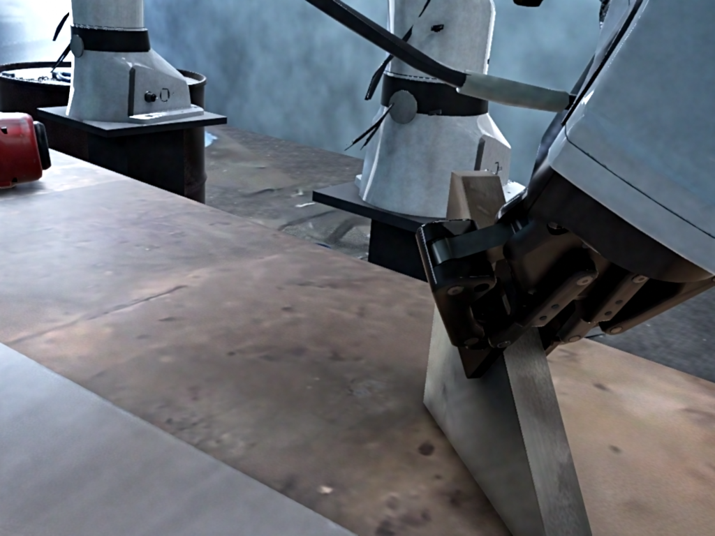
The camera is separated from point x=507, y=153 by 0.808 metres.
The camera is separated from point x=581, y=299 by 0.276 metres.
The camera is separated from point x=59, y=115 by 1.083 metres.
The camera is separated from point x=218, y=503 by 0.295 metres.
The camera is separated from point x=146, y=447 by 0.327 metres.
